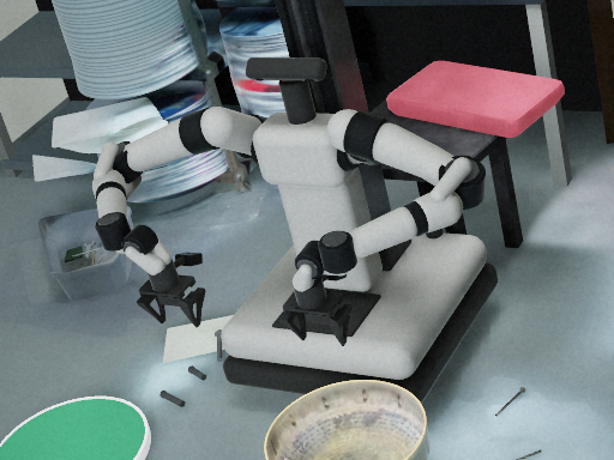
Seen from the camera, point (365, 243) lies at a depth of 2.49 m.
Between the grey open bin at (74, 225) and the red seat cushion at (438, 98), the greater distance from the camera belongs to the grey open bin.
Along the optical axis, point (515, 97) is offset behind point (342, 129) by 0.53 m.
